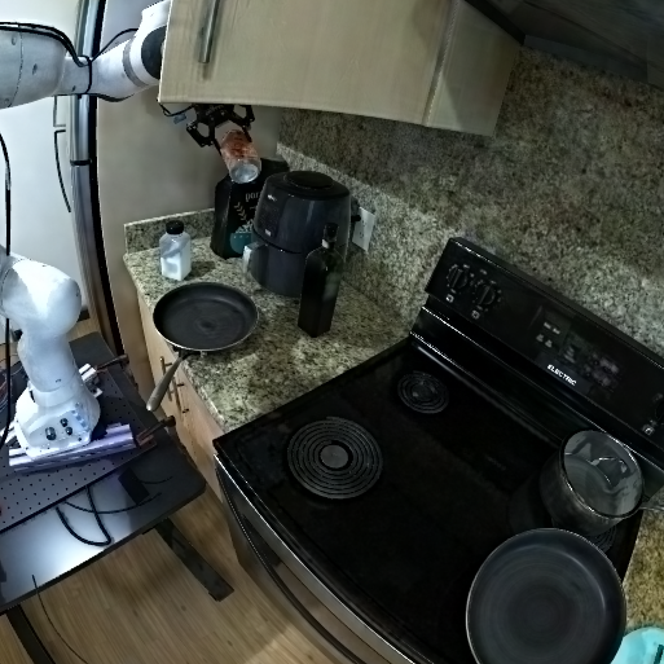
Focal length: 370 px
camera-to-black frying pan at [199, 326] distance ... 92.7 cm
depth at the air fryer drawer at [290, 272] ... 101.8 cm
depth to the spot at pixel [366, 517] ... 57.5 cm
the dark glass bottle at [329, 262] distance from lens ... 84.2 cm
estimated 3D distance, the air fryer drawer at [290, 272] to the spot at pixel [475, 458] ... 67.3 cm
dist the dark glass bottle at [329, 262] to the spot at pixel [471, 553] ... 67.3 cm
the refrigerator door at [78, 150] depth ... 82.4 cm
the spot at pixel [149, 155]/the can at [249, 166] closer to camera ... the can at [249, 166]
